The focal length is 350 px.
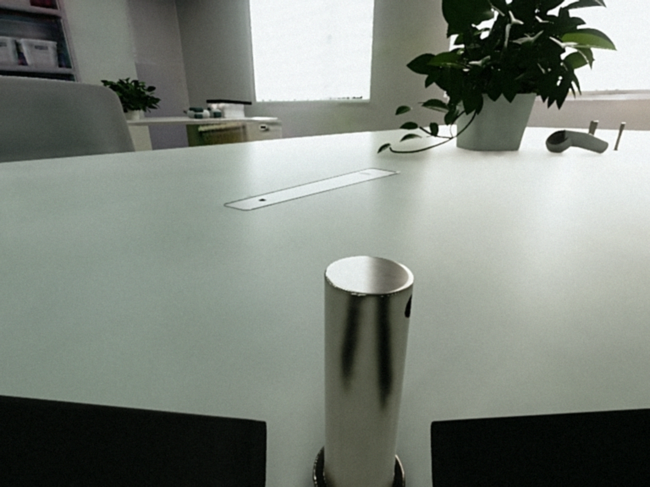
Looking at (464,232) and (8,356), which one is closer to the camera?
(8,356)

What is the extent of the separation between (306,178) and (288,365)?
39.6cm

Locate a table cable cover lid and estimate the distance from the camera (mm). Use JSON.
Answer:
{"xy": [355, 180], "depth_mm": 489}

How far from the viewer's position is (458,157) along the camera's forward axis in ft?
2.37

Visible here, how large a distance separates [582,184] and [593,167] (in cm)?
18.3

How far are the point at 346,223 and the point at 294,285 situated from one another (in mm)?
122

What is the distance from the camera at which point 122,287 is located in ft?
0.67

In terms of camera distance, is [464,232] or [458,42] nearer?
[464,232]

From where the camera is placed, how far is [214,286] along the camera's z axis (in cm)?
20.4

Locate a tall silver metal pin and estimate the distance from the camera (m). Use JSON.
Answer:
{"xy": [359, 351], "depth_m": 0.070}

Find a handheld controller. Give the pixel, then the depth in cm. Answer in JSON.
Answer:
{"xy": [563, 139], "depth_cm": 77.0}

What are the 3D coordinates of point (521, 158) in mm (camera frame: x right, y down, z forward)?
(401, -173, 711)

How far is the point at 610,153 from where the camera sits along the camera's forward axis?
0.79m

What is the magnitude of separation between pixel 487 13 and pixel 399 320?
0.83 m

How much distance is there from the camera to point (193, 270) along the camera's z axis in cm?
22.4

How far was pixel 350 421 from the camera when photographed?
7.7 centimetres

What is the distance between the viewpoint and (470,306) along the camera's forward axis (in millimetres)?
183

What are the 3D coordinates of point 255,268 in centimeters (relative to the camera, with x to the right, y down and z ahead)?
(-4.5, 1.6, 22.6)

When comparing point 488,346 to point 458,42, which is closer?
point 488,346

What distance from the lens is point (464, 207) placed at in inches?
14.29

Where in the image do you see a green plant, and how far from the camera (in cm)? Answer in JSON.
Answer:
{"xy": [487, 79], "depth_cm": 72.3}
